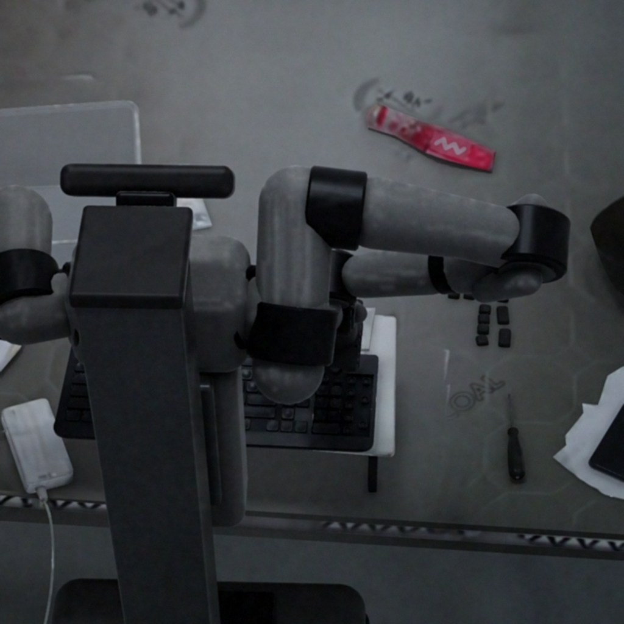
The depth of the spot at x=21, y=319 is 192 cm.
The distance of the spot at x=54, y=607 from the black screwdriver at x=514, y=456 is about 74 cm.
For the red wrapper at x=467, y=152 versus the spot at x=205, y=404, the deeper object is the red wrapper at x=467, y=152.
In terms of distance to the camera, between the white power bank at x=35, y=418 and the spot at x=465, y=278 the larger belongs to the white power bank at x=35, y=418.
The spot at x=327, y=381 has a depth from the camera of 242 cm.
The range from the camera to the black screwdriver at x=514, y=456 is 248 cm.
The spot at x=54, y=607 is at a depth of 268 cm.
